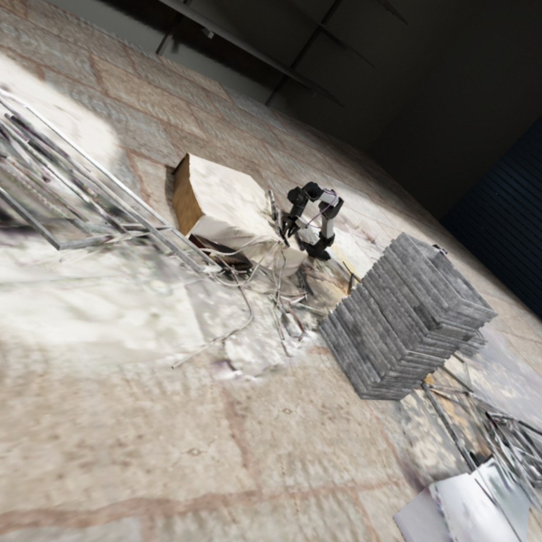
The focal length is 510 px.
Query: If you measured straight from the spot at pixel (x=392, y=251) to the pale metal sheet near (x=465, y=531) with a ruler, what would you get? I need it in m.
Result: 1.06 metres
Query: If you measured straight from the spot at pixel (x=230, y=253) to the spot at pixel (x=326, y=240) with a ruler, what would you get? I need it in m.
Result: 0.83 metres
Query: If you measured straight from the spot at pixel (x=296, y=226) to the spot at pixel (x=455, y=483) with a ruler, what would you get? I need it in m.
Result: 1.29 metres
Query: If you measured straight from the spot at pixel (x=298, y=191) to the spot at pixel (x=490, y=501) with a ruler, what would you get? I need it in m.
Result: 1.52 metres
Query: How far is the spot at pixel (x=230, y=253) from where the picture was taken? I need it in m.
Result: 2.18 metres
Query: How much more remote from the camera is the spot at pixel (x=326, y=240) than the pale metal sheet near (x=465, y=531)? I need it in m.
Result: 1.06 metres
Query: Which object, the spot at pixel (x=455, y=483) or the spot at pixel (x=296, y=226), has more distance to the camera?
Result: The spot at pixel (x=296, y=226)
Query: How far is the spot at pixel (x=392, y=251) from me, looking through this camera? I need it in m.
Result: 2.12 metres
